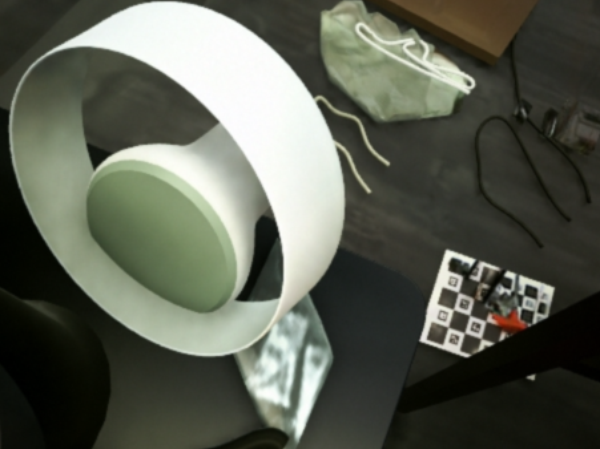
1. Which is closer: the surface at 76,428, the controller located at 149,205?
the controller located at 149,205
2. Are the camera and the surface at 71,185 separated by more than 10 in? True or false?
false
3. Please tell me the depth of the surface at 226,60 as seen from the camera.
approx. 4.2 in
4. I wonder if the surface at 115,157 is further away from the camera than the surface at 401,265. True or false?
false
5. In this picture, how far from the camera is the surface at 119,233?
approx. 5.9 in
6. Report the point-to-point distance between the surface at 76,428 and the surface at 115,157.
approx. 4.6 in
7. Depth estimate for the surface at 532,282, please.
approx. 44.6 in
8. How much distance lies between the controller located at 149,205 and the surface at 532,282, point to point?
approx. 45.5 in
